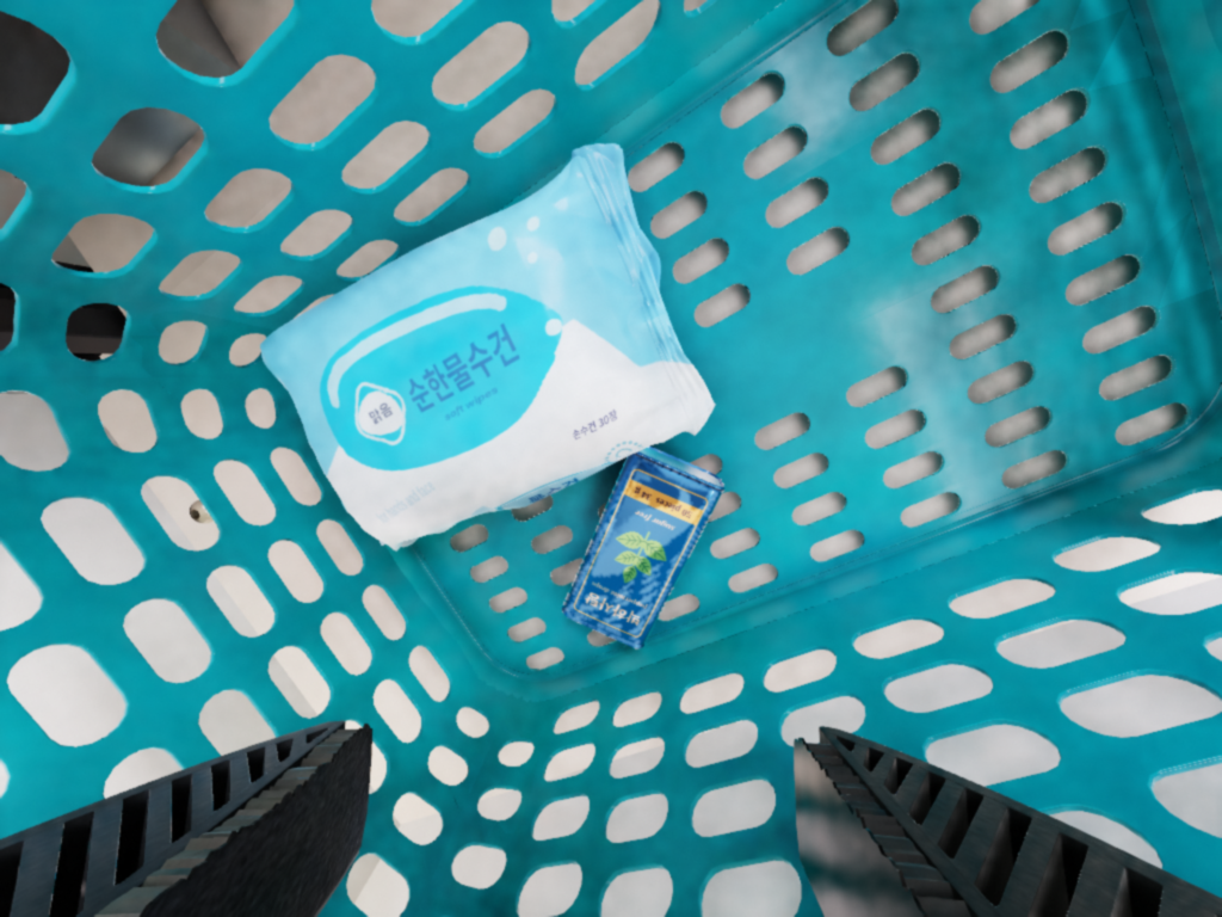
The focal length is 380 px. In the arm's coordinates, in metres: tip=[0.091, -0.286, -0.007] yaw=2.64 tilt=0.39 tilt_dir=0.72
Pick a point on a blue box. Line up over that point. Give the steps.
Blue box: pixel (668, 512)
Going straight down, the gripper lands at: (626, 559)
Gap right in the image ≈ 0.015 m
Gap up in the image ≈ 0.020 m
Image right, in the arm's axes = (cos(yaw), sin(yaw)) = (cos(2.64), sin(2.64)) = (-0.877, 0.481)
Image up, in the arm's axes = (-sin(yaw), cos(yaw)) = (-0.481, -0.877)
Move = gap right × image right + gap up × image up = 0.015 × (-0.877, 0.481) + 0.020 × (-0.481, -0.877) = (-0.023, -0.010) m
Goal = tip + move = (0.091, -0.286) + (-0.023, -0.010) = (0.068, -0.296) m
Length of the move = √((-0.023)² + (-0.010)²) = 0.025 m
Lined up already (within 0.02 m)? 0.025 ≥ 0.02, so no
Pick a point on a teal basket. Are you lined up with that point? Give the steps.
Teal basket: pixel (832, 325)
Going straight down, the gripper lands at: (626, 559)
Gap right in the image ≈ 0.074 m
Gap up in the image ≈ 0.088 m
Image right, in the arm's axes = (cos(yaw), sin(yaw)) = (cos(2.64), sin(2.64)) = (-0.877, 0.481)
Image up, in the arm's axes = (-sin(yaw), cos(yaw)) = (-0.481, -0.877)
Move = gap right × image right + gap up × image up = 0.074 × (-0.877, 0.481) + 0.088 × (-0.481, -0.877) = (-0.107, -0.042) m
Goal = tip + move = (0.091, -0.286) + (-0.107, -0.042) = (-0.016, -0.328) m
Length of the move = √((-0.107)² + (-0.042)²) = 0.115 m
Lined up (within 0.02 m)? 0.115 ≥ 0.02, so no
